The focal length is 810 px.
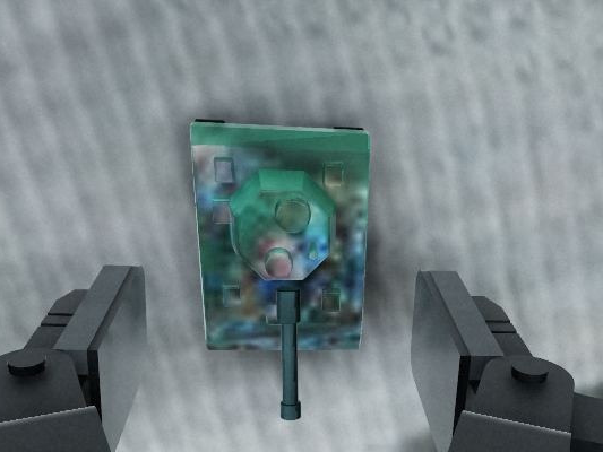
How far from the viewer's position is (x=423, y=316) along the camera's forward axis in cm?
14.7

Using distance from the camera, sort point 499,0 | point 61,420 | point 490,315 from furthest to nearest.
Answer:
1. point 499,0
2. point 490,315
3. point 61,420

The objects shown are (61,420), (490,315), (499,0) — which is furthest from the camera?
(499,0)

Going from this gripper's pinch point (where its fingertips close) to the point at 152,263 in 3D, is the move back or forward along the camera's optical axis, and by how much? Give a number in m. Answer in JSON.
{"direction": "forward", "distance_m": 0.027}

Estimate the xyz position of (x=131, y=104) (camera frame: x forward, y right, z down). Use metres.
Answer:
(0.169, -0.036, -0.025)

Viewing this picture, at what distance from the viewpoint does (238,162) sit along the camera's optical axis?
0.157 metres

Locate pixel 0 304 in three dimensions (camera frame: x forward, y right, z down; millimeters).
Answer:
(182, -68, 18)

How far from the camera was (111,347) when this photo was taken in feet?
0.412

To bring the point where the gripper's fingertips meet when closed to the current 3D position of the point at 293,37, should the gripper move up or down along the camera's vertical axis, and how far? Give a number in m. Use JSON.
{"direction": "up", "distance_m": 0.057}

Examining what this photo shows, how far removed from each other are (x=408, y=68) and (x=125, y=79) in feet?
0.193

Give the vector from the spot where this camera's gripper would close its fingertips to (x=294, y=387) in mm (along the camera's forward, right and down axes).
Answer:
(6, 3, 14)

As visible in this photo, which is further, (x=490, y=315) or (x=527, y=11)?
(x=527, y=11)

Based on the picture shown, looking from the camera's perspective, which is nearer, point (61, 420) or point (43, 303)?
point (61, 420)

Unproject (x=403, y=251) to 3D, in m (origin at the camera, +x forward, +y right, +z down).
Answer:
(0.180, 0.023, 0.006)

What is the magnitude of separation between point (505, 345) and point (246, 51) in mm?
79

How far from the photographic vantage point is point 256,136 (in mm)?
157

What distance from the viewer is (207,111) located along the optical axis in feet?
0.555

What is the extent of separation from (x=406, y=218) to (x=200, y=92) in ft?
0.171

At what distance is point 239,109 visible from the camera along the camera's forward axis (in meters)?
0.169

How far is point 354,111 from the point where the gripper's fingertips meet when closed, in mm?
48

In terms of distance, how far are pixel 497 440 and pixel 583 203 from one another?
10.2cm

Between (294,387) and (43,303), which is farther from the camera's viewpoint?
(43,303)

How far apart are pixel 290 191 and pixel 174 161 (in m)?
0.033

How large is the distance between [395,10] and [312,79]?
0.022m

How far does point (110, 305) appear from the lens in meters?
0.131

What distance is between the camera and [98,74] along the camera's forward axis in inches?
6.56

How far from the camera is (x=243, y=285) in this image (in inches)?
6.46
